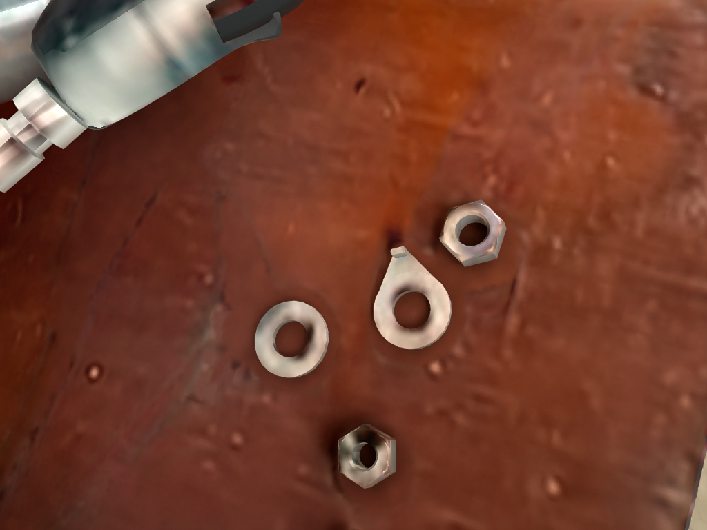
distance camera the hex nut at (x=452, y=221)
Measure in inches.
6.0

distance camera the surface at (x=57, y=81)
Measure in inches.
4.5

distance camera the tab washer at (x=395, y=279)
Measure in inches.
6.2

distance camera the plain washer at (x=286, y=366)
Measure in inches.
6.3

distance camera the small nut at (x=364, y=479)
Measure in inches.
5.7

distance camera the surface at (x=70, y=7)
Measure in inches.
4.7

What distance separates the surface at (x=698, y=483) from the camera? Measure in inches.
5.2

